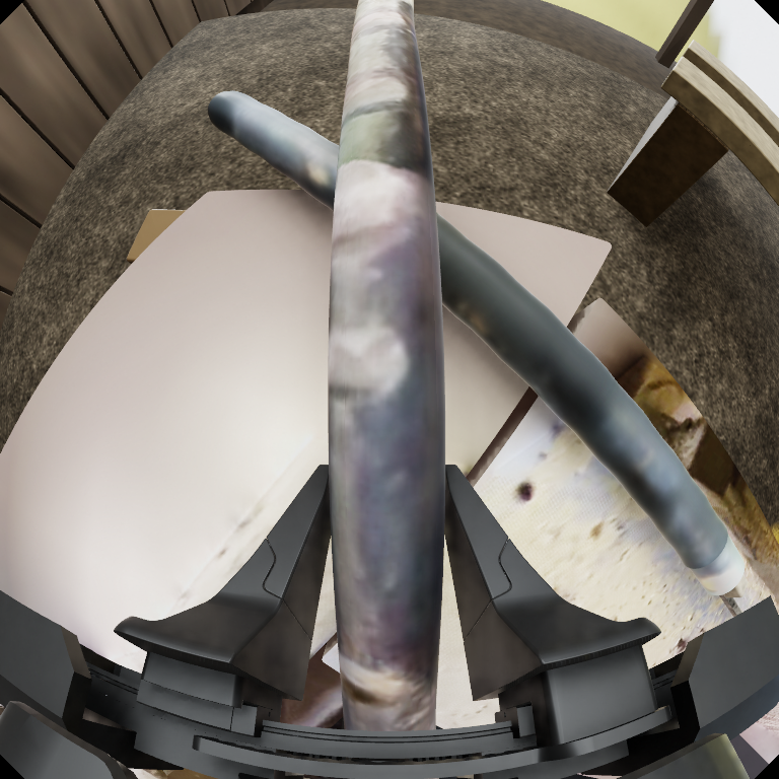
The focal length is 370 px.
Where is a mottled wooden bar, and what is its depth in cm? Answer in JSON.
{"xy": [400, 478], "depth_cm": 9.3}
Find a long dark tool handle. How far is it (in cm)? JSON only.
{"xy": [541, 361], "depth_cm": 17.9}
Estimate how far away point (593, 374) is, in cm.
17.3
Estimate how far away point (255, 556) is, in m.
0.079
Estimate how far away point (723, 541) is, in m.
0.157
